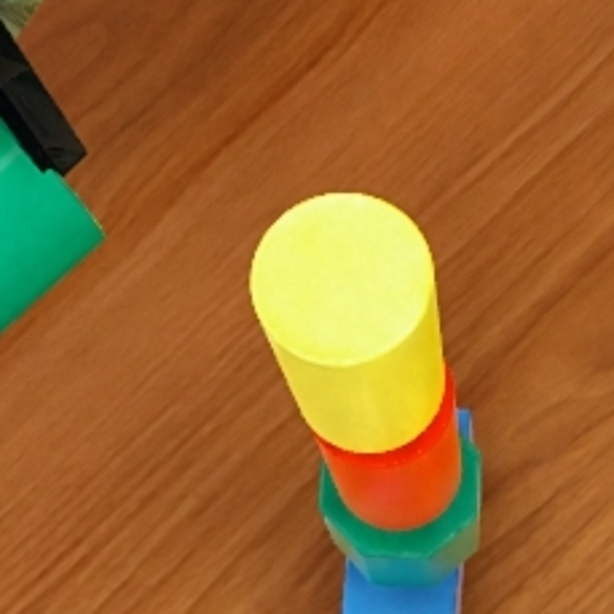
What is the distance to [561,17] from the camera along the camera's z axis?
0.500 meters

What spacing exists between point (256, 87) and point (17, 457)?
137 millimetres

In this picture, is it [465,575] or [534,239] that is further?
[534,239]

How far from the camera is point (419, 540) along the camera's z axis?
36.3 centimetres

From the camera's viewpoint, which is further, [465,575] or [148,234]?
[148,234]

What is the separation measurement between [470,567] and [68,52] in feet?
0.685

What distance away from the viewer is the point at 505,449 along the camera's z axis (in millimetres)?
455

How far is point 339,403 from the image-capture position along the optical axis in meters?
0.275

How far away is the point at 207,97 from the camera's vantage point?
0.505 m

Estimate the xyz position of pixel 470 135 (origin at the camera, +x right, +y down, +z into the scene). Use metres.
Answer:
(0.050, -0.053, 0.490)

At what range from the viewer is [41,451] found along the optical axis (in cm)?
47.2

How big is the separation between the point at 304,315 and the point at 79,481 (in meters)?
0.227

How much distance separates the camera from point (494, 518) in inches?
17.65

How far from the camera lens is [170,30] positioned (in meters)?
0.514

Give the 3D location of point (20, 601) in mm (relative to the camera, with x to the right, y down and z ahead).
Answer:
(-83, 85, 457)

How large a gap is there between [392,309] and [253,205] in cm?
24.0

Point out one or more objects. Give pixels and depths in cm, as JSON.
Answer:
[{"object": "yellow round rod", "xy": [315, 296], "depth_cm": 25.7}, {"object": "red round rod", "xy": [411, 467], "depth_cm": 31.3}, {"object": "green octagonal block", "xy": [357, 542], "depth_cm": 36.5}, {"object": "green half round block", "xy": [1, 221], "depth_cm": 22.5}, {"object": "blue block", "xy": [382, 604], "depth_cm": 40.0}]
